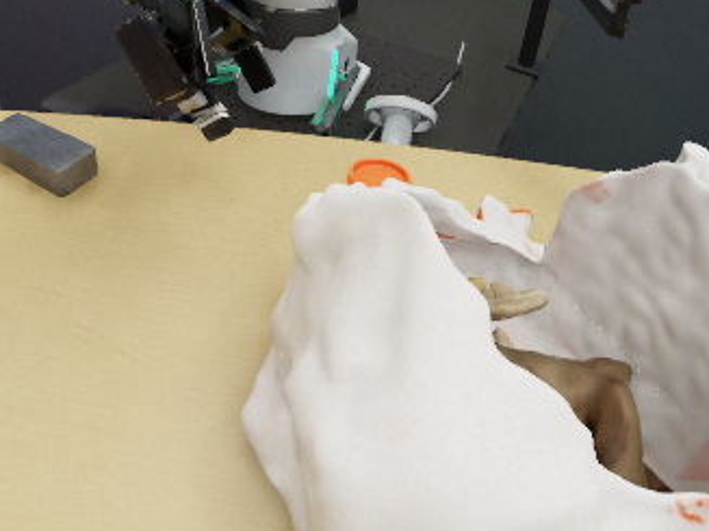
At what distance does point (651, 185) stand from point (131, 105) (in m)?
0.687

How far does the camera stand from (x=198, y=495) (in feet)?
0.986

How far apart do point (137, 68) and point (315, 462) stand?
281mm

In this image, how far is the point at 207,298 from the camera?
1.350ft

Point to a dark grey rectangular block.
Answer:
[42,152]

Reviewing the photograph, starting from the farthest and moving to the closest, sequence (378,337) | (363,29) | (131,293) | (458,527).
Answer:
1. (363,29)
2. (131,293)
3. (378,337)
4. (458,527)

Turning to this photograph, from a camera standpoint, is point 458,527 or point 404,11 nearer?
point 458,527

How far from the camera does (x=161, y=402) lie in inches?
13.45

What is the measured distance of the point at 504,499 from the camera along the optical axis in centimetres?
16.9

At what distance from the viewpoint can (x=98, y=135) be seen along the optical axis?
1.812 ft

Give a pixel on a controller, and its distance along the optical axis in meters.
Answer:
(397, 122), 0.688 meters

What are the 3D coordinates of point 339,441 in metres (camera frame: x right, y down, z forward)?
(-0.005, 0.059, 0.190)

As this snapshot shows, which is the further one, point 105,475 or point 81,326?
point 81,326

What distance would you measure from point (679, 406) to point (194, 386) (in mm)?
303

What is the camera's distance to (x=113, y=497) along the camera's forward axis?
28.9 centimetres

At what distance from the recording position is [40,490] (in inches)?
11.07

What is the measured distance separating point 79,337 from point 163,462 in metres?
0.115

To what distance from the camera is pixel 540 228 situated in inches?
20.70

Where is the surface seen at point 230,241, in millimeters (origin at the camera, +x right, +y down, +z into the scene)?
(-98, -19, 460)
